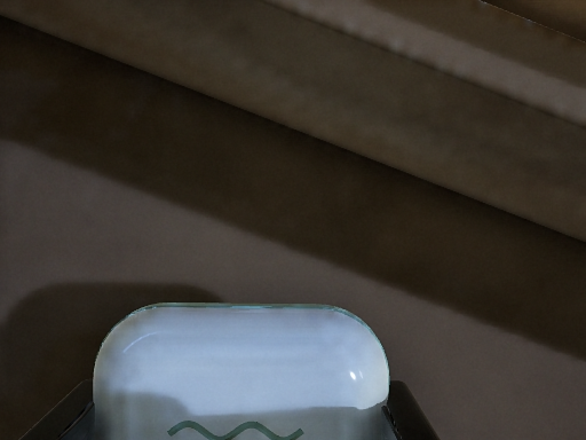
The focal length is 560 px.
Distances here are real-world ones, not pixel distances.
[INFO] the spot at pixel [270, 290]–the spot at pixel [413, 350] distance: 4 centimeters.
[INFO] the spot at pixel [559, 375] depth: 15 centimeters.
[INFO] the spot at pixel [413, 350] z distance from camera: 15 centimeters.
